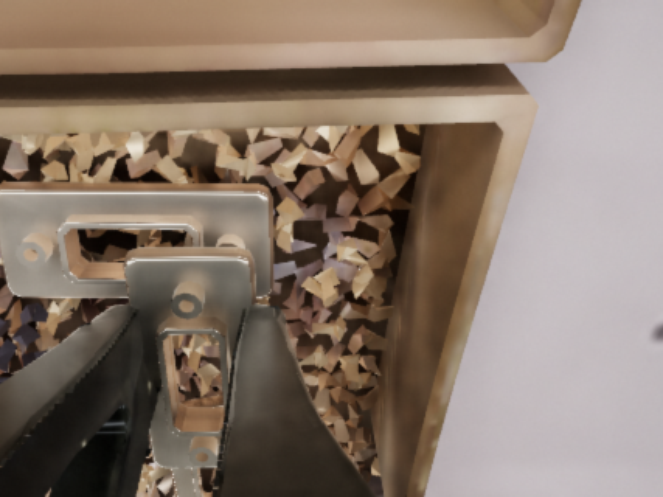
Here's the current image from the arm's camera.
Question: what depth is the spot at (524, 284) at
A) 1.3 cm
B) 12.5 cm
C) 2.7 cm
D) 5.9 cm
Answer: B

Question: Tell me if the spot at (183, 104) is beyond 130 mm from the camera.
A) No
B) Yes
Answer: A

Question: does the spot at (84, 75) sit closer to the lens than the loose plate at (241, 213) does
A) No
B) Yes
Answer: B

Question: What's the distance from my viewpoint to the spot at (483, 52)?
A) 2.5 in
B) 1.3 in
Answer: A

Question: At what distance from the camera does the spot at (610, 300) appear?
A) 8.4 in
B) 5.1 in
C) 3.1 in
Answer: B

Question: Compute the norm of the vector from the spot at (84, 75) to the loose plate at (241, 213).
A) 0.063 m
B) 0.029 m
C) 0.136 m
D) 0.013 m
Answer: B

